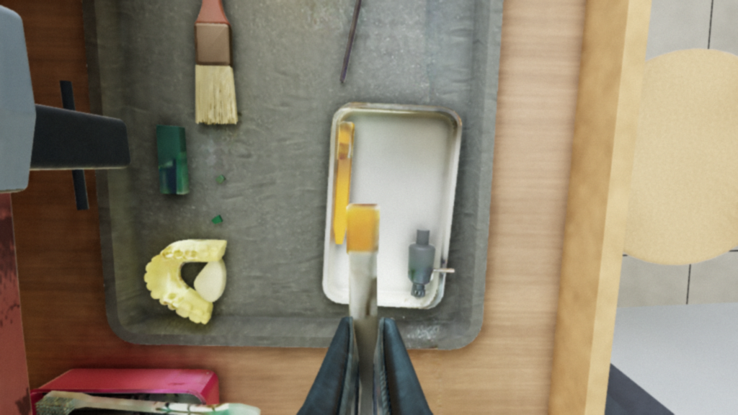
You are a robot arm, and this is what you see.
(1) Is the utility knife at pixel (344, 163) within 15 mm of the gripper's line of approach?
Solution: No
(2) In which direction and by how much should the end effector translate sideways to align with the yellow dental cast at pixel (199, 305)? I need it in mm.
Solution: 130 to the left
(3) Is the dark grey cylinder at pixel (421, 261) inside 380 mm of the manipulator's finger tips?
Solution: Yes
